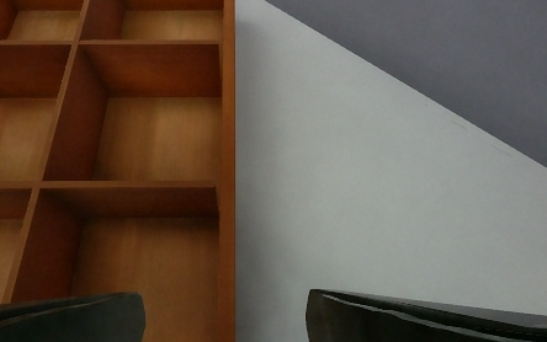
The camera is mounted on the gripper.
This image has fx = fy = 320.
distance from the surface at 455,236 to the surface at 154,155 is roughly 184 millimetres
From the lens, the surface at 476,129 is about 234 millimetres away.
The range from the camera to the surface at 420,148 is 223 millimetres.
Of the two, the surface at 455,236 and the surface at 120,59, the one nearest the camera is the surface at 120,59.
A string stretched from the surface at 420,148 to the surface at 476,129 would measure 44 millimetres.
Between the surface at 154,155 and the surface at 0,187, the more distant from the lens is the surface at 154,155.
